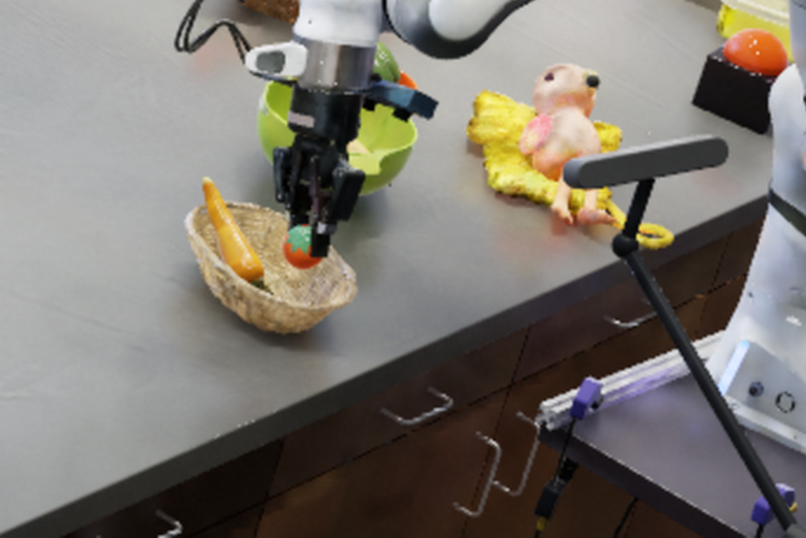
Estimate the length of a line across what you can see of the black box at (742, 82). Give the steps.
True size ≈ 12.7 cm
Edges: (730, 119), (760, 28)
Size in the image = √((760 - 730)² + (119 - 28)²) = 96 px
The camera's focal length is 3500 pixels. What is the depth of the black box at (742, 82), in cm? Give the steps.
Distance = focal length · true size / size in the image = 3500 · 12.7 / 96 = 463.0 cm
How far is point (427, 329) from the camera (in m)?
3.79
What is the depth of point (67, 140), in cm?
397.0
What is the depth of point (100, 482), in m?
3.28
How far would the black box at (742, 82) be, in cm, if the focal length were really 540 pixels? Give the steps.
Distance = focal length · true size / size in the image = 540 · 12.7 / 96 = 71.4 cm
